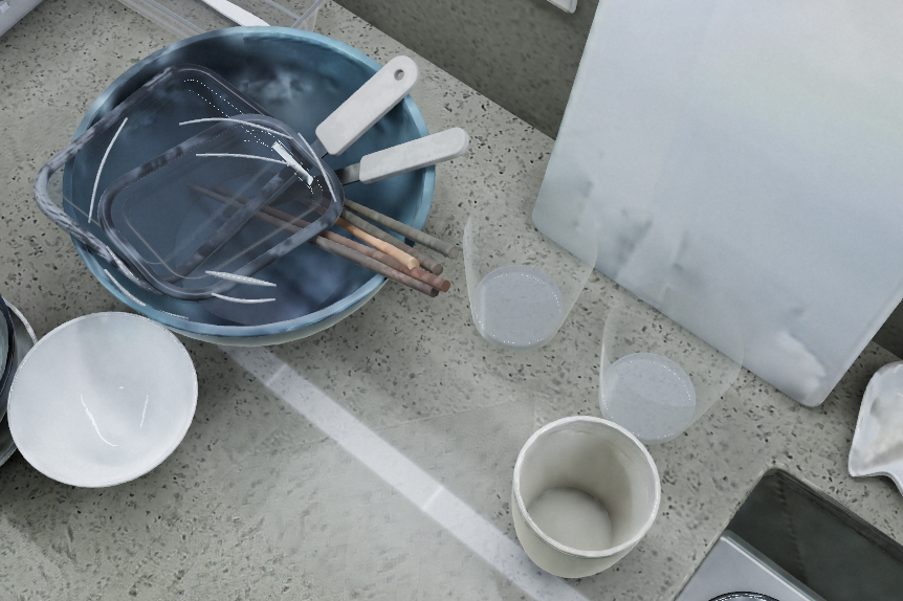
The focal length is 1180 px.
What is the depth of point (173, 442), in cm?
78.0
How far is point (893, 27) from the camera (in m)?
0.629
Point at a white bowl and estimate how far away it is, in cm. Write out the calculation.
Pixel: (111, 402)
Opposite edges: (7, 399), (196, 399)
Span in pixels = 196 - 7 = 189 px
Physical span ~ 12.7 cm
Distance from the camera = focal length * physical span / span in pixels = 1180 * 12.7 / 189 = 79.3 cm
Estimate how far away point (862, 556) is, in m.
0.834
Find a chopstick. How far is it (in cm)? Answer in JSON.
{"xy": [389, 272], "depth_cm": 76.5}
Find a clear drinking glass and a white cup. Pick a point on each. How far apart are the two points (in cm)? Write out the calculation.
Clear drinking glass: at (658, 388), depth ~ 84.0 cm
White cup: at (578, 481), depth ~ 80.5 cm
Offset across the image ~ 8.7 cm
Depth offset = 84.0 - 80.5 = 3.5 cm
Straight-line distance = sqrt(offset across the image**2 + depth offset**2) = sqrt(8.7**2 + 3.5**2) = 9.4 cm
